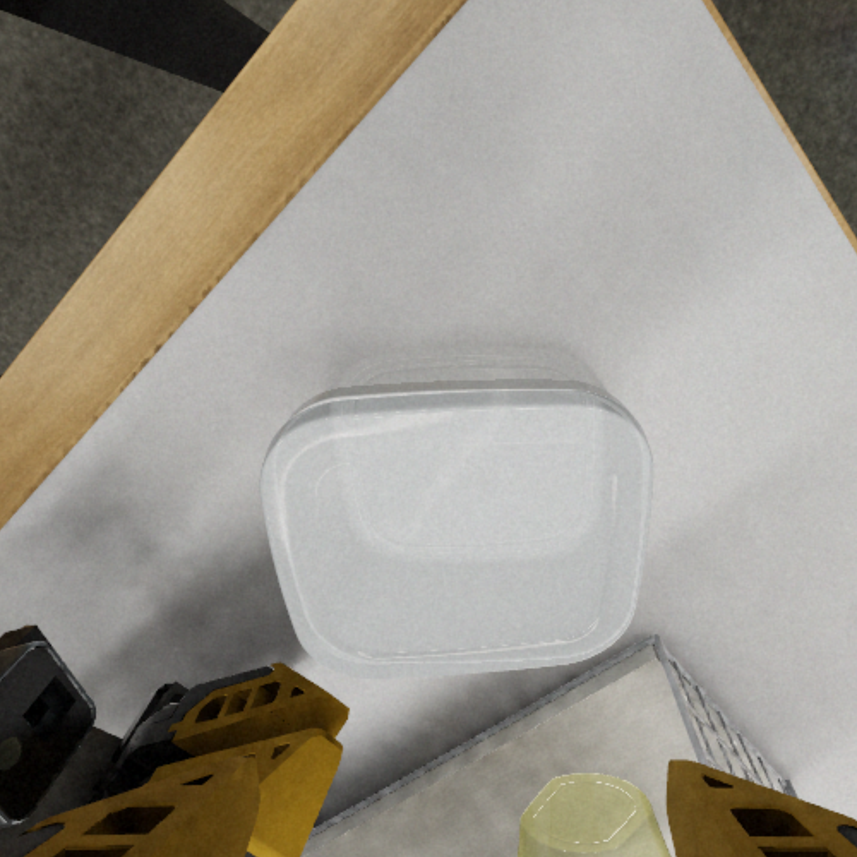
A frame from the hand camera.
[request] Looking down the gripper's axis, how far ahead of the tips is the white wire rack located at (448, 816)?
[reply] 16.9 cm forward.
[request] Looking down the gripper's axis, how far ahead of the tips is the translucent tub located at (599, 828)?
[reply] 12.8 cm forward.
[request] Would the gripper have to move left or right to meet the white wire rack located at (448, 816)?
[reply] Looks like left.
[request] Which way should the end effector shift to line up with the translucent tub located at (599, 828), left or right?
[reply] The answer is right.
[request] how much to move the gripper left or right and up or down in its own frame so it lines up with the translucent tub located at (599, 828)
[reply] Go 5.8 cm right and 14.9 cm down.
